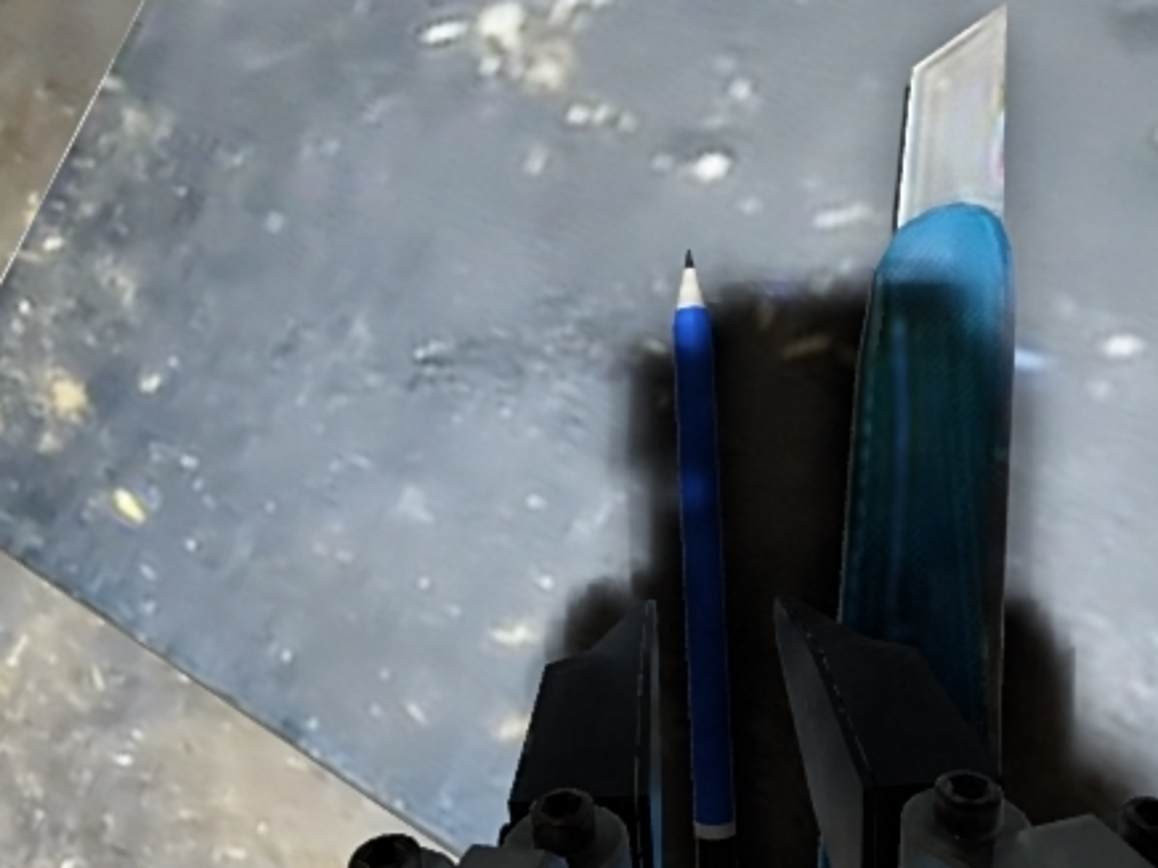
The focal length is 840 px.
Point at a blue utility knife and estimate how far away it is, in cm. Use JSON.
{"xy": [912, 327], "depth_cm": 14.5}
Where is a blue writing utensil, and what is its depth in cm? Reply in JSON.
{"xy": [689, 423], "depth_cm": 15.9}
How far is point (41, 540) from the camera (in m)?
0.187
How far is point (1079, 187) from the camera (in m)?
0.157
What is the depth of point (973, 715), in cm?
14.0
